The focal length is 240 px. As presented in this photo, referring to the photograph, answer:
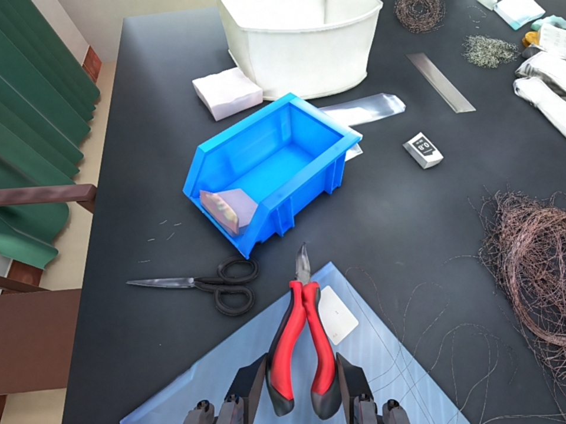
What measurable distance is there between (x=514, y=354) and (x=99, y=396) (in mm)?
392

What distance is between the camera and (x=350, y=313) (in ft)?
0.82

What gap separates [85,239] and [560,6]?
1918mm

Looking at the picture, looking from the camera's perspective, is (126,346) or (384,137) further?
(384,137)

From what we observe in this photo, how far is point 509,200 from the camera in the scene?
29.7 cm

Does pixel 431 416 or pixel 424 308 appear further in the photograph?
pixel 424 308

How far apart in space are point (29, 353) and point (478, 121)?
1171 millimetres

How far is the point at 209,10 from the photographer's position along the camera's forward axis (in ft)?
2.24

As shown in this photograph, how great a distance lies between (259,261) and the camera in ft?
0.96

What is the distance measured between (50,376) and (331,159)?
88.8 cm

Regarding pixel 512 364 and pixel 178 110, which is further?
pixel 178 110

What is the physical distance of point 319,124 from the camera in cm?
30.9

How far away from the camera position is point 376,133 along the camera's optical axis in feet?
1.28

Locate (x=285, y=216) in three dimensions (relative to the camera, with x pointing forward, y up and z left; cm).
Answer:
(30.2, -0.5, -0.7)

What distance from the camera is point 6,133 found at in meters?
1.09

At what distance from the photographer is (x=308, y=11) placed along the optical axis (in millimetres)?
528

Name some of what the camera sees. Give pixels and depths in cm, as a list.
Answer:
- clear plastic packet (363, 110): 41.9 cm
- red handled pliers (275, 364): 17.0 cm
- translucent strip (415, 58): 49.6 cm
- blue plastic crate (283, 149): 38.1 cm

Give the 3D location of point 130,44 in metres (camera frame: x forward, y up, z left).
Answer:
(0.603, 0.386, 0.339)
